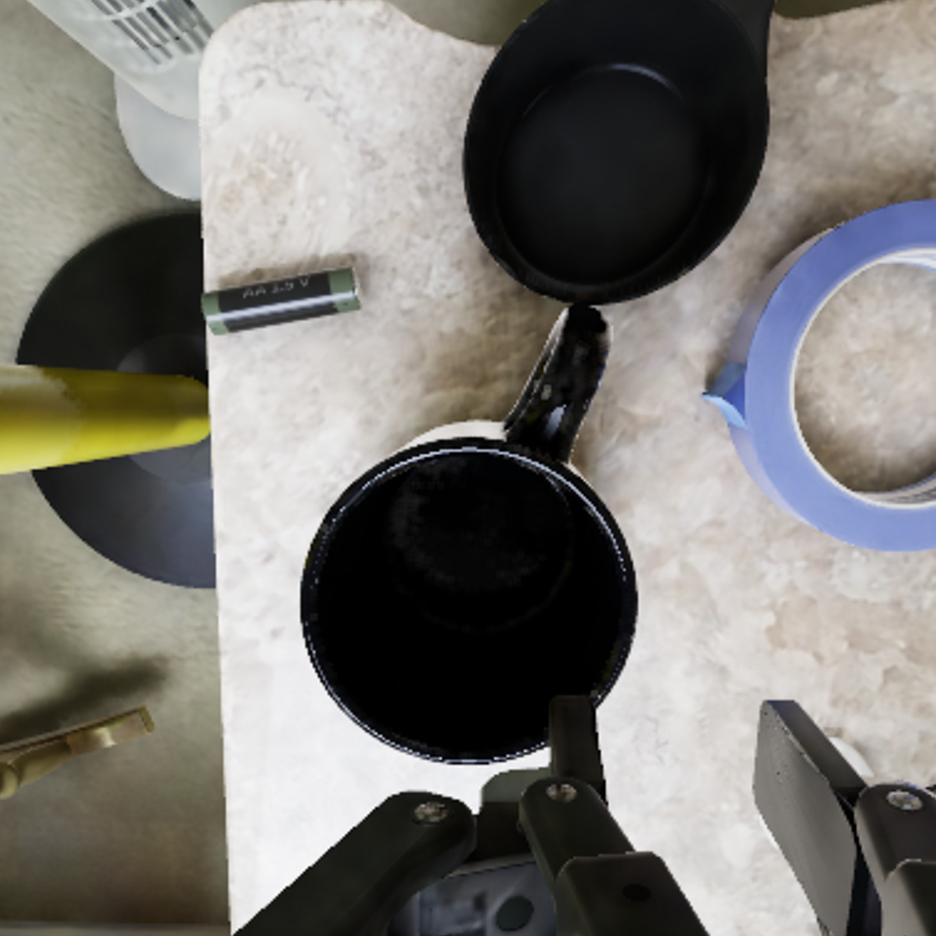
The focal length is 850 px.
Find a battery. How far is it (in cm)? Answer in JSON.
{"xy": [261, 301], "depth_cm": 27.1}
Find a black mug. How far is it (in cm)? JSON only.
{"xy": [400, 631], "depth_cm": 27.8}
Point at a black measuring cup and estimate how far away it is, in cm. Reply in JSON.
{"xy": [579, 194], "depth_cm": 27.6}
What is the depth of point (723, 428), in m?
0.294
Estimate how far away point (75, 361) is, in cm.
78.4
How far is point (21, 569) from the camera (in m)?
0.867
